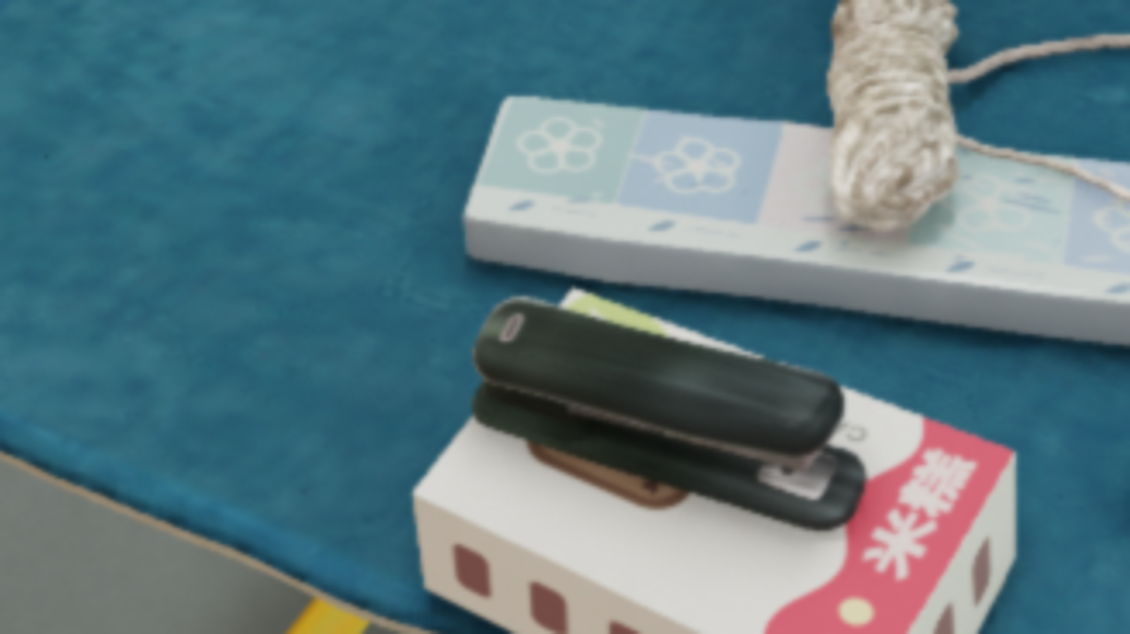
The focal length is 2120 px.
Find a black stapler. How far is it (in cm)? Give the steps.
Position in the image: (604, 384)
Opposite edges: (475, 345), (864, 467)
Size in pixels = √((864 - 475)² + (467 - 345)²) = 408 px
Actual size ≈ 13.0 cm
Distance = focal length × actual size / size in pixels = 2120 × 13.0 / 408 = 67.5 cm
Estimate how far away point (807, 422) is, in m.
0.637
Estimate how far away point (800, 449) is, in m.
0.639
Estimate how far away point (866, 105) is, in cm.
80.5
